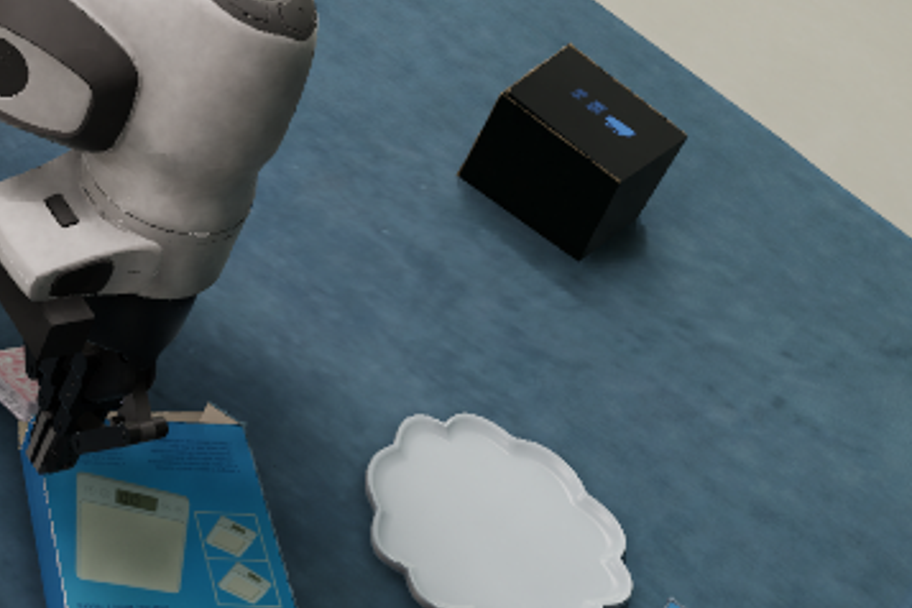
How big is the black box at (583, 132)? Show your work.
True span ≈ 13.3 cm
Edges: (521, 221), (620, 82)
Span in the image = √((620 - 521)² + (221 - 82)²) = 171 px
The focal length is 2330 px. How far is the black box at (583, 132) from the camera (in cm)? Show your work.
Depth = focal length × true span / span in the image = 2330 × 13.3 / 171 = 181.2 cm
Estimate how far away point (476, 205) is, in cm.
174.9
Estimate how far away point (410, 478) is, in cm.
149.7
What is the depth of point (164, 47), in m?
1.080
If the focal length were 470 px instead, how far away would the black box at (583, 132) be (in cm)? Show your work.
Depth = focal length × true span / span in the image = 470 × 13.3 / 171 = 36.6 cm
